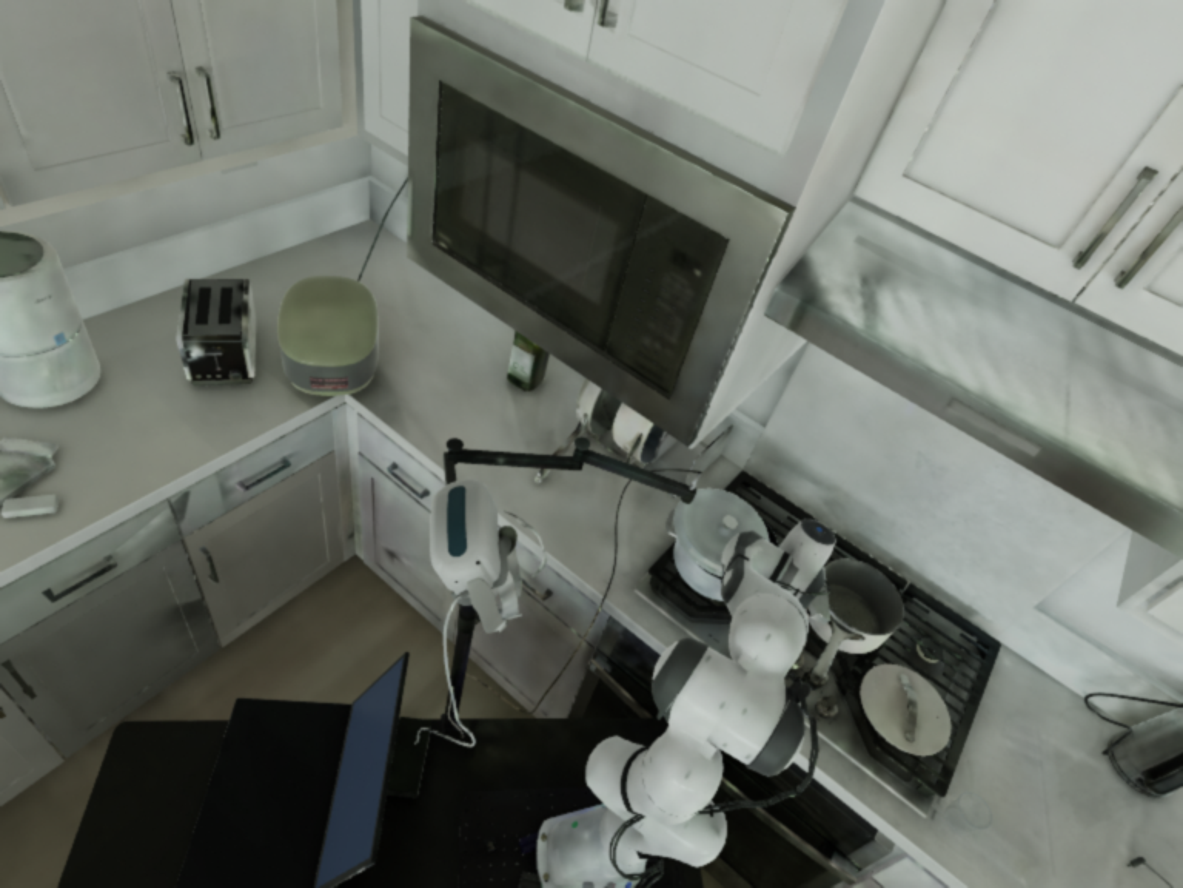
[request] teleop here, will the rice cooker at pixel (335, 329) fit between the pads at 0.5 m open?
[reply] yes
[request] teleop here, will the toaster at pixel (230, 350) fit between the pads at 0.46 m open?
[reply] yes
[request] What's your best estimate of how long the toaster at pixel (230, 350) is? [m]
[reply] That's around 0.29 m.
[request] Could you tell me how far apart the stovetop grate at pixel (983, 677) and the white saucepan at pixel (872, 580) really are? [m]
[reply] It comes to 0.33 m.
